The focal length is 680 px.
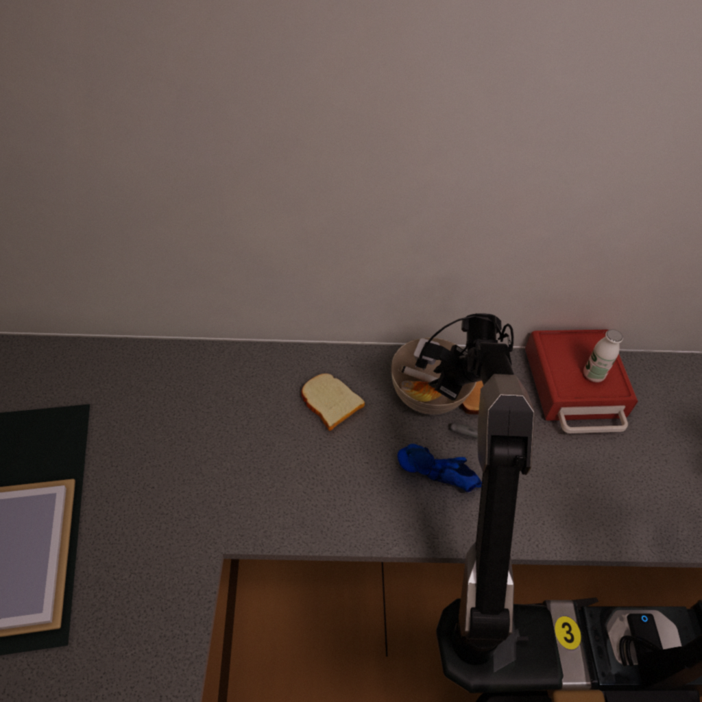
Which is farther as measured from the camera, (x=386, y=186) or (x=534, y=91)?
(x=386, y=186)

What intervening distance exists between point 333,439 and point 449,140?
26.48 inches

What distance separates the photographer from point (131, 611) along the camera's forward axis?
125.0 centimetres

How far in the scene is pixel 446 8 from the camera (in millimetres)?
1054

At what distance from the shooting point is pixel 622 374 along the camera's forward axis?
156.9 centimetres

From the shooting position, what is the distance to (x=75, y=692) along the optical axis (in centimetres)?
116.1

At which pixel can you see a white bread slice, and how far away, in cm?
[334, 407], 153.6 cm

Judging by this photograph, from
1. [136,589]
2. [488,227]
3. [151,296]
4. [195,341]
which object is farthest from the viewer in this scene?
[195,341]

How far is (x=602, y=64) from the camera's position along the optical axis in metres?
1.129

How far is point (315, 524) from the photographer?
1377 mm

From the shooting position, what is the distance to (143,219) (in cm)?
137.4

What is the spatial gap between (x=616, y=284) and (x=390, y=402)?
57.5 cm

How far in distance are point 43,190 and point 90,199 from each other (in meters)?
0.087

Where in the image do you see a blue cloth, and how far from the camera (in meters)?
[448, 474], 1.416 meters

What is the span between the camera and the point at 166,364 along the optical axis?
160.8cm

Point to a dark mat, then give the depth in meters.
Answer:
(33, 455), 1.435 meters

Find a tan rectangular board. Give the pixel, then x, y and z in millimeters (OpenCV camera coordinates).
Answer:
[64, 551], at (-546, 383, 1300)

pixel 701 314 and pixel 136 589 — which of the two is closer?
pixel 136 589

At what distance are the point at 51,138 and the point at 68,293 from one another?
1.349 feet

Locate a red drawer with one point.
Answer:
(561, 388)

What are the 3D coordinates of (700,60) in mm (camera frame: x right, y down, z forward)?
(578, -480, 1125)

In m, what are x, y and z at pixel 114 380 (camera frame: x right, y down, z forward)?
(-0.546, 0.067, 1.571)

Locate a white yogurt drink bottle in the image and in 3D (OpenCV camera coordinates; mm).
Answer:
[606,360], at (556, 20, 1482)
